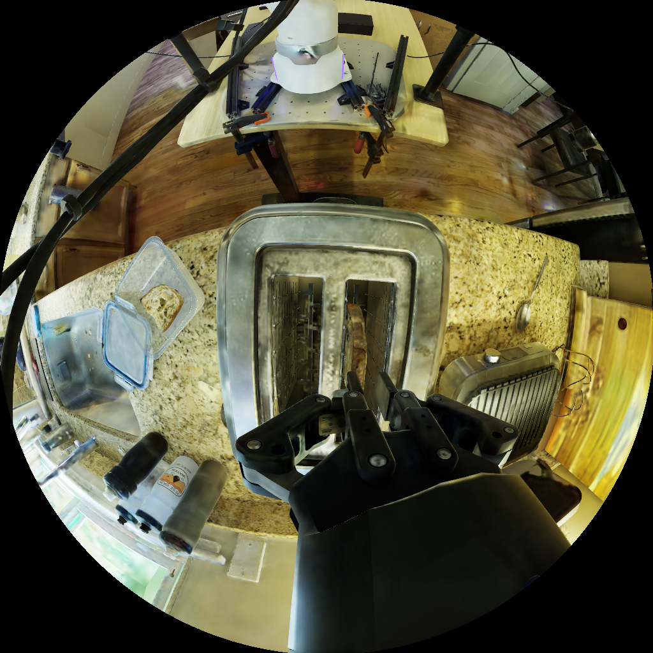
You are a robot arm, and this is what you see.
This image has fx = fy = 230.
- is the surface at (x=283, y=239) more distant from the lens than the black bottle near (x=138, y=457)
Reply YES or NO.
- NO
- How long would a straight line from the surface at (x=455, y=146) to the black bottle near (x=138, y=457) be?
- 215.2 centimetres
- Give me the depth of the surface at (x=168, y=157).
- 106.1 centimetres
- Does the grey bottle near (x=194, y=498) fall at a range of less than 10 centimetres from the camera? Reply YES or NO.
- NO
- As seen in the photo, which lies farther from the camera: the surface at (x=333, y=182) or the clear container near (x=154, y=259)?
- The surface at (x=333, y=182)
